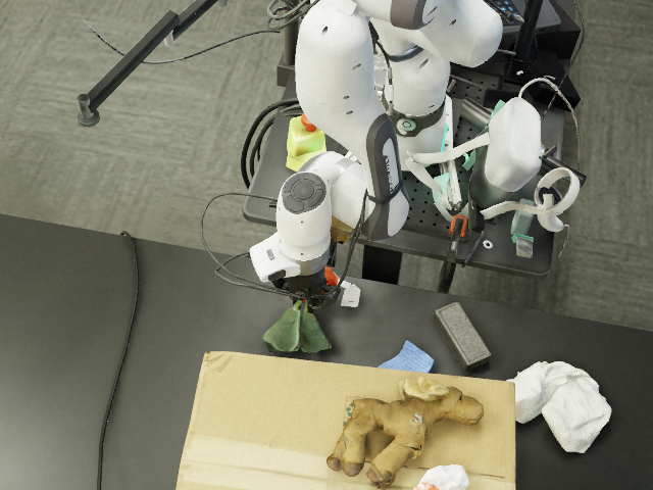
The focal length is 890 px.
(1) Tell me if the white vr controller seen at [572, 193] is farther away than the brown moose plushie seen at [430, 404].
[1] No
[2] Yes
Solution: 2
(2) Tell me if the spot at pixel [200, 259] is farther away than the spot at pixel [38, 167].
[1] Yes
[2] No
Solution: 2
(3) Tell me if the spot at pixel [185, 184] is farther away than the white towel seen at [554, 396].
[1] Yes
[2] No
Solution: 1
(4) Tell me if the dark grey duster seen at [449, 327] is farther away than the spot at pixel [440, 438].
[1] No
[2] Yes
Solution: 2
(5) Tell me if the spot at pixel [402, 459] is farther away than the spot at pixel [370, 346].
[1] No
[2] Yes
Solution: 1
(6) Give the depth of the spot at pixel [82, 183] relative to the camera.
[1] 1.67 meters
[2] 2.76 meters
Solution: 2
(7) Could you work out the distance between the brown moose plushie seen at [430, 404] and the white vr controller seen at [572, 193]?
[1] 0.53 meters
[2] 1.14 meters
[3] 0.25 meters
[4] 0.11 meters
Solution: 1
